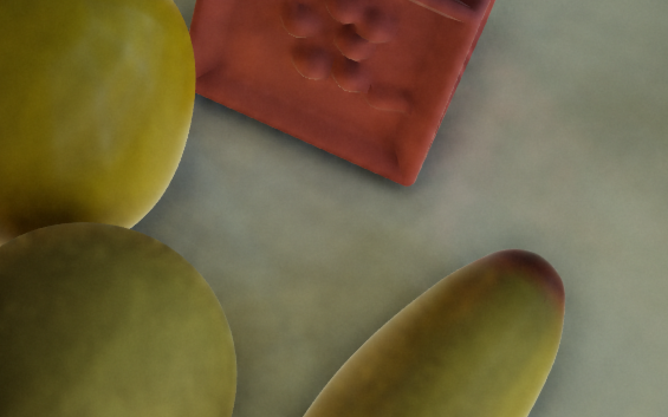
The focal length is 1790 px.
The yellow banana at column 460, row 412 has a depth from the camera of 31 centimetres.
From the viewpoint of this photo, the point at column 657, row 39 is 41 centimetres away.
From the lens, the point at column 384, row 75 is about 35 centimetres away.
Seen from the camera, the point at column 224, row 34 lies further off than the point at column 211, row 371 by about 7 centimetres.
The additional distance from the camera to the point at column 222, row 84, beyond the point at column 160, row 58, is 6 centimetres.
